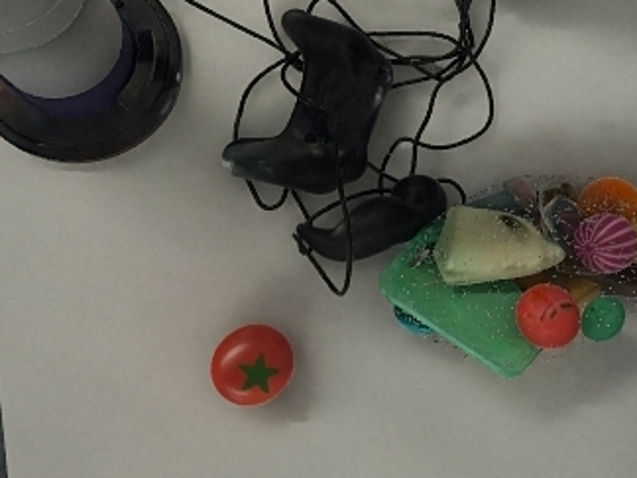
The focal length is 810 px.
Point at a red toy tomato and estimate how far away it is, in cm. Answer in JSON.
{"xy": [268, 358], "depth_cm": 59.2}
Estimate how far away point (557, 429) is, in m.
0.660
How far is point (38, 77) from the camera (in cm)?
54.3
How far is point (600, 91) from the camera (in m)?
0.722
